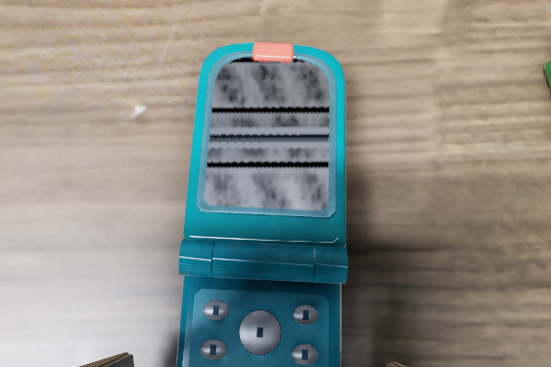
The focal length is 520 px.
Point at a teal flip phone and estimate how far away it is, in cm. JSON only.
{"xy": [255, 258], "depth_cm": 15.3}
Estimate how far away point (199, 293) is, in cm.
15.8
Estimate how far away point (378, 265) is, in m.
0.179
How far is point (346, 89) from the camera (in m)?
0.198
